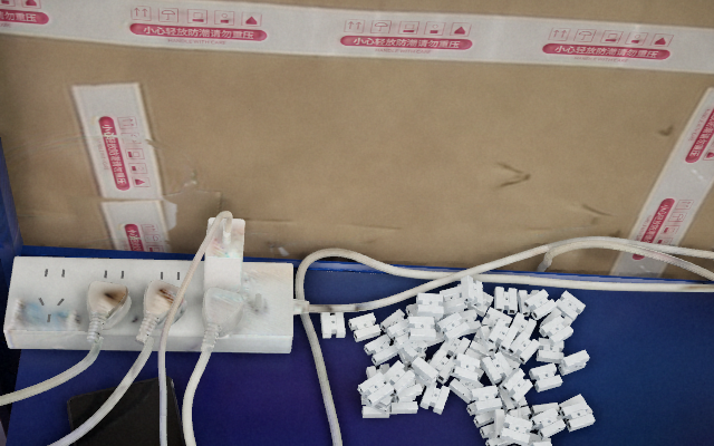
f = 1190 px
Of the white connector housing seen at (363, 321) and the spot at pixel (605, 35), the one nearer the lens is the spot at pixel (605, 35).
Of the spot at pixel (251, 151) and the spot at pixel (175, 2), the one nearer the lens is the spot at pixel (175, 2).
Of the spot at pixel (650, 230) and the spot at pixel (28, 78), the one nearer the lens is the spot at pixel (28, 78).
